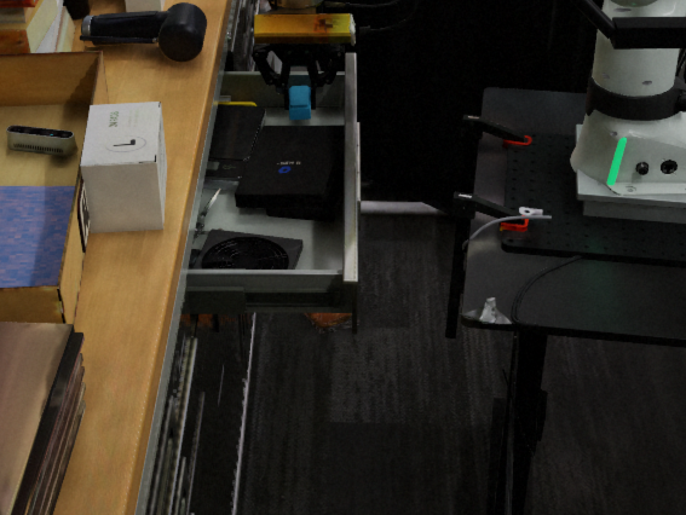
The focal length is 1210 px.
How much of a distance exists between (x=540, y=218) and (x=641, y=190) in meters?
0.15

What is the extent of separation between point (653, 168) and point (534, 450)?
0.50 m

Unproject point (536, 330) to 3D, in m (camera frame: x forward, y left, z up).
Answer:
(1.523, -0.244, -0.092)

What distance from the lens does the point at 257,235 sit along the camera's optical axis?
62.81 inches

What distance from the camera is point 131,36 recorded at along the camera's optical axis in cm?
169.0

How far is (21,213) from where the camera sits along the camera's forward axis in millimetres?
1363

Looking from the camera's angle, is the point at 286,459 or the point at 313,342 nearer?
the point at 286,459

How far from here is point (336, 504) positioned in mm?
2297

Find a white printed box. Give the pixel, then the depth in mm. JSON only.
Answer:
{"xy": [117, 158], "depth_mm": 1315}

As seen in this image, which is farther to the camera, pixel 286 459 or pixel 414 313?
pixel 414 313

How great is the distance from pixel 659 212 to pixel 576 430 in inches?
35.10

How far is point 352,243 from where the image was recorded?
1478 millimetres

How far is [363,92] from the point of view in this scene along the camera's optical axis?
9.743ft

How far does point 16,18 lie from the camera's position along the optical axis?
5.133ft

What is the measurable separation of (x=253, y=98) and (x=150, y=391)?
81.5 cm

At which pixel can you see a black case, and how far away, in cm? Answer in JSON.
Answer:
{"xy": [280, 155], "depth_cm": 171.7}

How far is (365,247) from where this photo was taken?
295.5 centimetres

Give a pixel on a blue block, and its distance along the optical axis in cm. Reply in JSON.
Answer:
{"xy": [297, 94], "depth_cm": 181.6}

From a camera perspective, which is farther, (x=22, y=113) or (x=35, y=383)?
(x=22, y=113)

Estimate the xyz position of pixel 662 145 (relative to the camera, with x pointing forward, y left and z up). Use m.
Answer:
(1.638, -0.434, 0.152)
